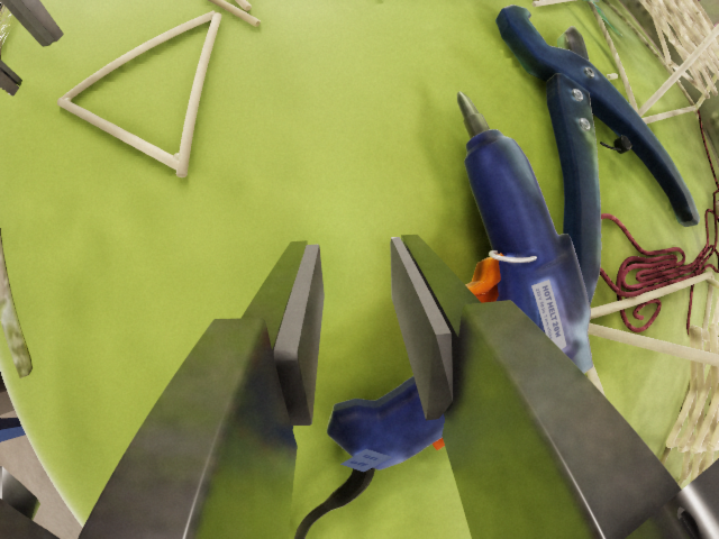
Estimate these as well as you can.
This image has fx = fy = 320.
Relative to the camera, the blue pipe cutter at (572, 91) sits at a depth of 130 millimeters.
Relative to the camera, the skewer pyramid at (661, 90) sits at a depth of 131 millimeters.
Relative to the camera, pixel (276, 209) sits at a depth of 122 millimeters.
